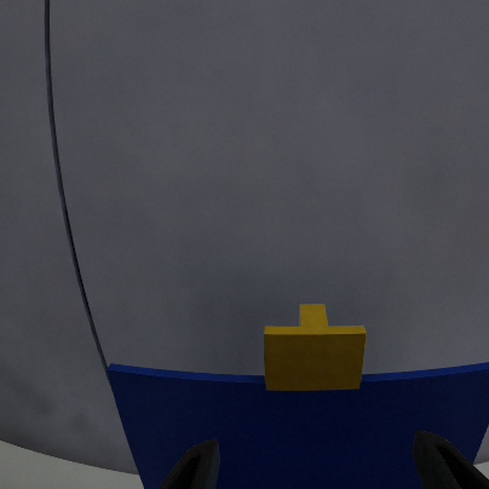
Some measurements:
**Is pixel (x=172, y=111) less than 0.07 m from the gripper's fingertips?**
No

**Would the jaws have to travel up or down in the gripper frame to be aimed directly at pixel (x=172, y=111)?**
Up

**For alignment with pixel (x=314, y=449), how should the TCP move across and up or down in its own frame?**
0.002 m right; 0.035 m down

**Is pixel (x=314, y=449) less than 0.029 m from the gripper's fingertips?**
No

